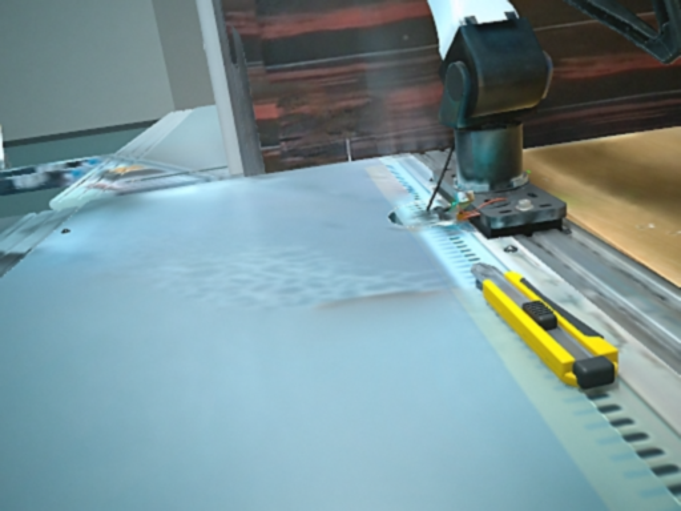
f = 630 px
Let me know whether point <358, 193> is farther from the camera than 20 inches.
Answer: yes
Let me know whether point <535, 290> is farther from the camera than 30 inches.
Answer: no
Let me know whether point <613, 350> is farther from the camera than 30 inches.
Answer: no
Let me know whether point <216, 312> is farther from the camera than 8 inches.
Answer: yes
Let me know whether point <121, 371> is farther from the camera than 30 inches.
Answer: no
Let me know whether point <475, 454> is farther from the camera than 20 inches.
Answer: no
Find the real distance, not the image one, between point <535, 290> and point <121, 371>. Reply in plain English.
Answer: It's about 10.2 inches.
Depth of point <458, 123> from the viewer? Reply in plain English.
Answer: 22.2 inches or so.
